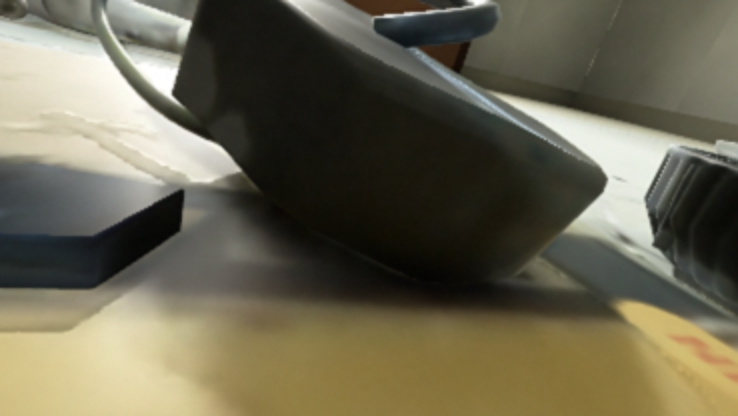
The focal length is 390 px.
Depth of pixel (123, 153) from the viewer? Round it. Reply in plain English.
12 cm, roughly.
How far is pixel (13, 73) from me, looking through this camera? Round it. Reply in plain English.
18 cm from the camera.
Give me the depth of pixel (445, 147). Round it. Reply in plain English.
9 cm, roughly.
